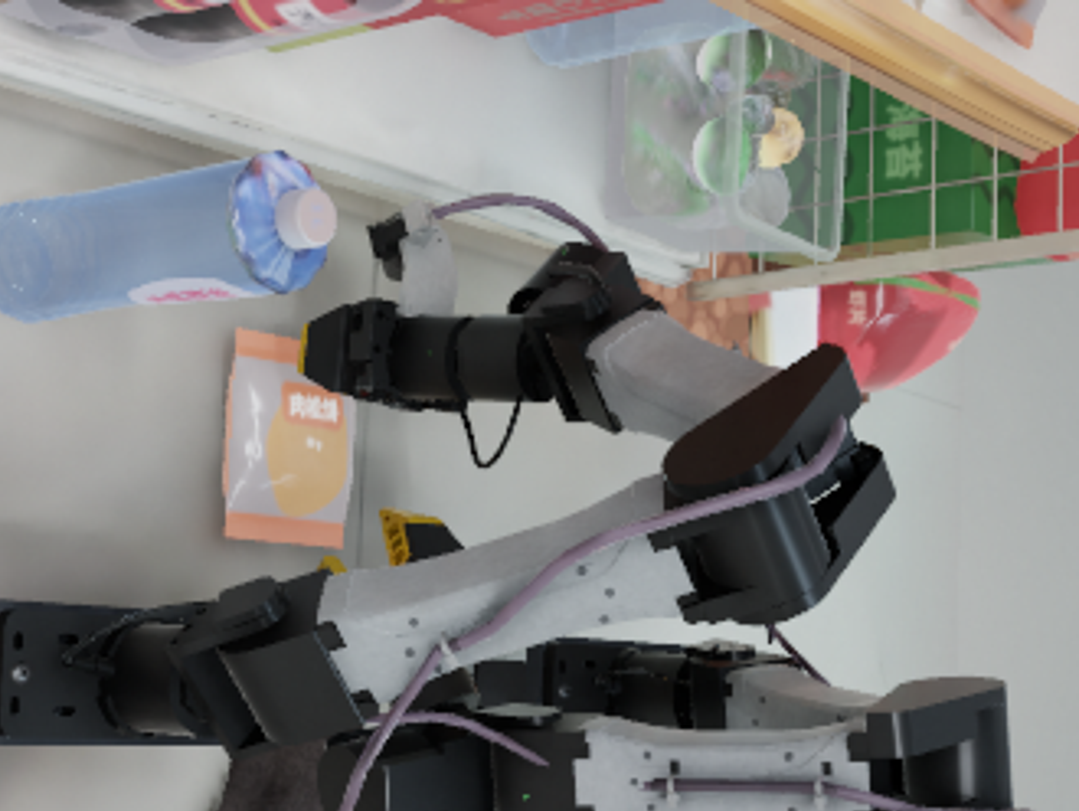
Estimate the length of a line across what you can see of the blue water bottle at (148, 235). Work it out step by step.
Real span ≈ 7.2 cm
Edge pixels: (138, 180), (162, 304)
Apparent span = √((162 - 138)² + (304 - 180)²) = 126 px
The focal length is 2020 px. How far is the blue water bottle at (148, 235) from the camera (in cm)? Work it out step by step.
Distance from the camera = focal length · real span / apparent span = 2020 · 7.2 / 126 = 115.4 cm
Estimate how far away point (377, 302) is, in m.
1.33
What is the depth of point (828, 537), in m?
1.05
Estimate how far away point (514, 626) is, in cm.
104.8
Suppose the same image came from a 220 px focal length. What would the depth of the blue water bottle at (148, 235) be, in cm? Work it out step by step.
Distance from the camera = focal length · real span / apparent span = 220 · 7.2 / 126 = 12.6 cm
